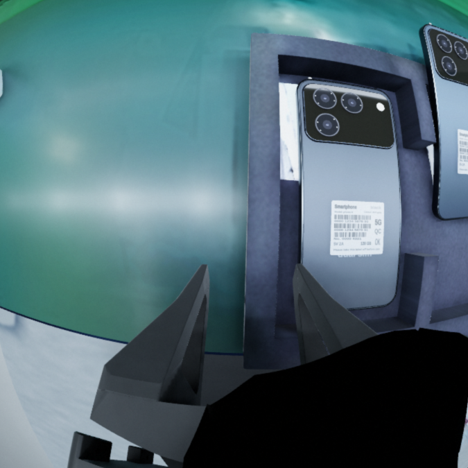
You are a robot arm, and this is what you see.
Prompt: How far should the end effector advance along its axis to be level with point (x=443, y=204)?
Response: About 4.1 cm, forward only.

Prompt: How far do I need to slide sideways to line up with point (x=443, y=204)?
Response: It comes to 14.9 cm to the right.

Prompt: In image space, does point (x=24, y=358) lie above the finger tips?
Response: No.

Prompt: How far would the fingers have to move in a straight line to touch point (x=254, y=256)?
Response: Close to 1.2 cm.

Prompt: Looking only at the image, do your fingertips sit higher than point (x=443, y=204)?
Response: No.

